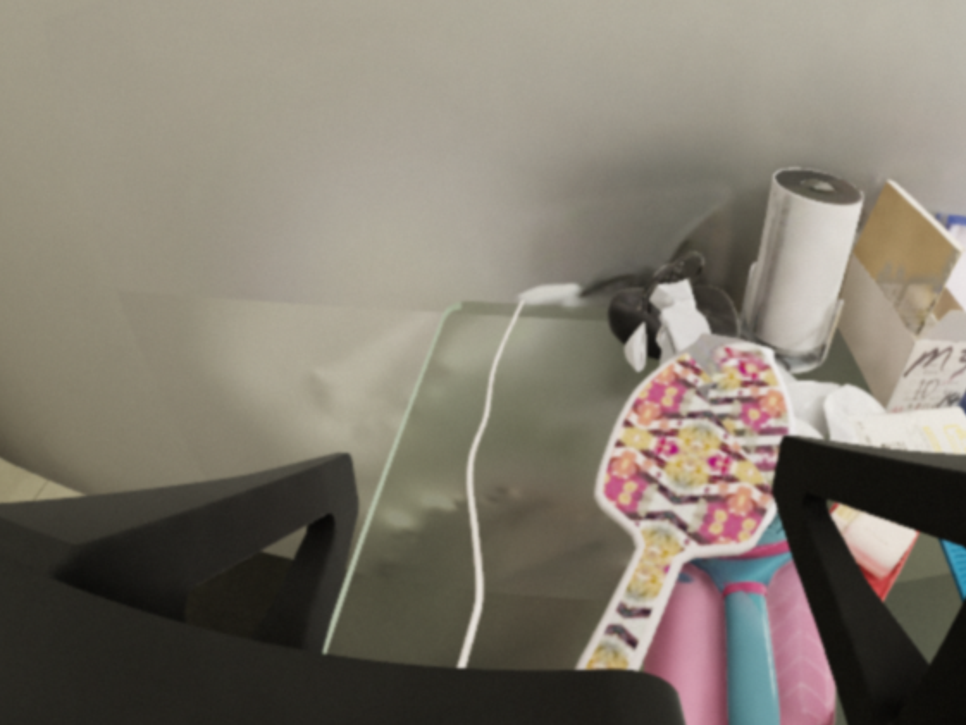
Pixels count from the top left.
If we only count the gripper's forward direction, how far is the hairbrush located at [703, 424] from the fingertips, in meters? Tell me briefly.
Roughly 0.161 m.
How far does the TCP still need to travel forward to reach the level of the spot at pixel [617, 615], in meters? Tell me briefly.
Around 0.085 m forward.
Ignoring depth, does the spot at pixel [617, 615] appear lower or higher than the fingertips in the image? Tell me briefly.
In the image, the spot at pixel [617, 615] appears lower than the fingertips.
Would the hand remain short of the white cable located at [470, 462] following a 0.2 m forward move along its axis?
yes
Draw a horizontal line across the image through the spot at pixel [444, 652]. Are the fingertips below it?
No.
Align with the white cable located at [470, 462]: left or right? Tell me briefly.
left
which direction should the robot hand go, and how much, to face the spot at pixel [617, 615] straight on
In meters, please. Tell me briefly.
Slide 0.029 m right and 0.131 m down.
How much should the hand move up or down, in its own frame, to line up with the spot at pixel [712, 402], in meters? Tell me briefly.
It's 0.064 m down in the gripper's frame.
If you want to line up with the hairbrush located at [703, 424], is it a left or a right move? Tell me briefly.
For the hairbrush located at [703, 424], it's right.
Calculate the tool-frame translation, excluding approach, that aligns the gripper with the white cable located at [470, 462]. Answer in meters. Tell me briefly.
Shift 0.063 m left and 0.187 m down.
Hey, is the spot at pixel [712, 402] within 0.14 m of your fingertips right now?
no
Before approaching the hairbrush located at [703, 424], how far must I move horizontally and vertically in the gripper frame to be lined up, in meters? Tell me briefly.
It's 0.081 m right and 0.072 m down.
